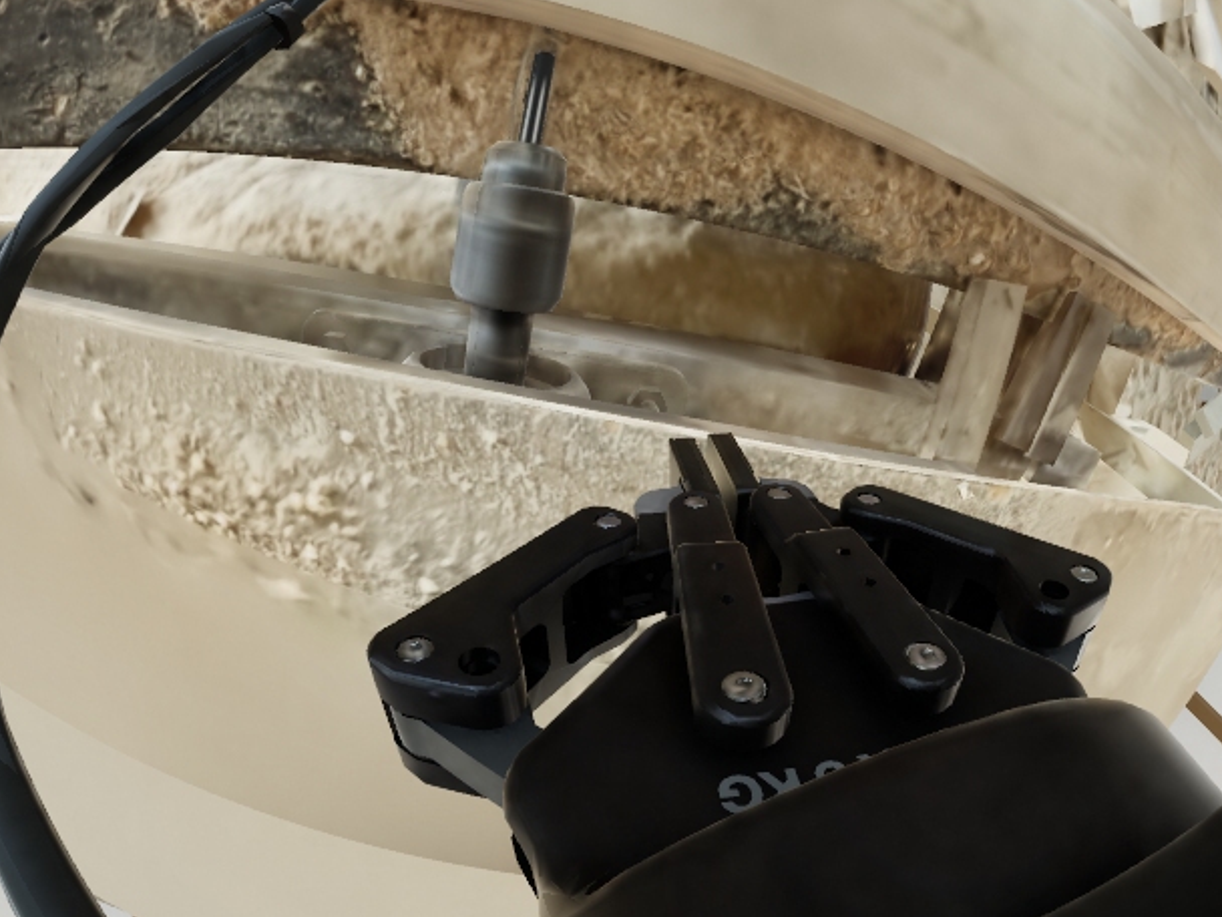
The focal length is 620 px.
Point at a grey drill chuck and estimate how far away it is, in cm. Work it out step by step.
Location: (517, 190)
Opposite edges: (460, 208), (572, 225)
Apparent size = √((572 − 460)² + (225 − 208)²) = 113 px
Actual size ≈ 5.0 cm
Depth = focal length × actual size / apparent size = 620 × 5.0 / 113 = 27.4 cm
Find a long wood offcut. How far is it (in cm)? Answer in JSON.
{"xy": [1208, 23], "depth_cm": 60.0}
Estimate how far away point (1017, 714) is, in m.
0.035
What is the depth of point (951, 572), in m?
0.101
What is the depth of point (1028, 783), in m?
0.028
